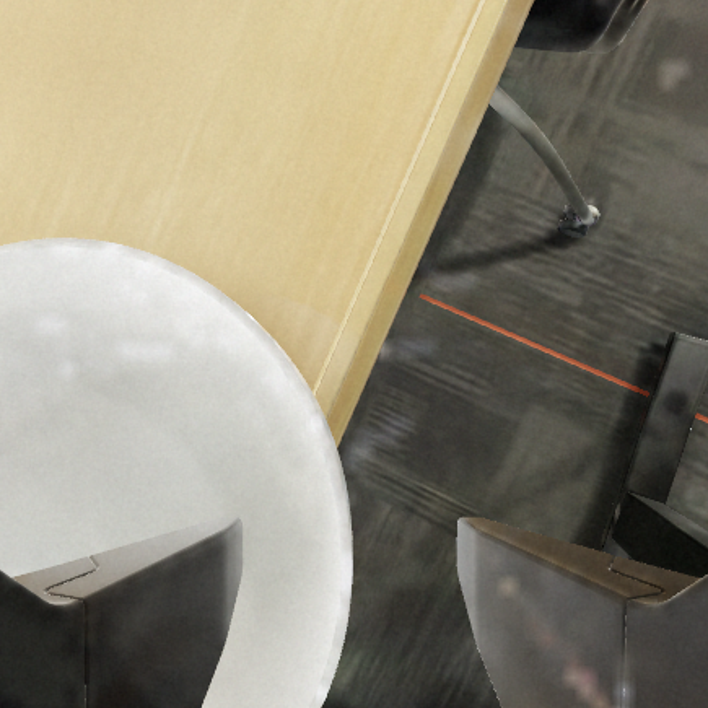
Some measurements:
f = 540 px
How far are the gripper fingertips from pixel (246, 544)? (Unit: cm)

11.7 centimetres

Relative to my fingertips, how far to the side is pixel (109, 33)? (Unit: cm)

left: 9.7 centimetres

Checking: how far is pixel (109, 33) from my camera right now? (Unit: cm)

22.1 centimetres

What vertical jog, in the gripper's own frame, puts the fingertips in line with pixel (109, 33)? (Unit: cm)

up: 16.3 centimetres

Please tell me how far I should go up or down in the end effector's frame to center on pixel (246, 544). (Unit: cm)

down: 4.0 centimetres

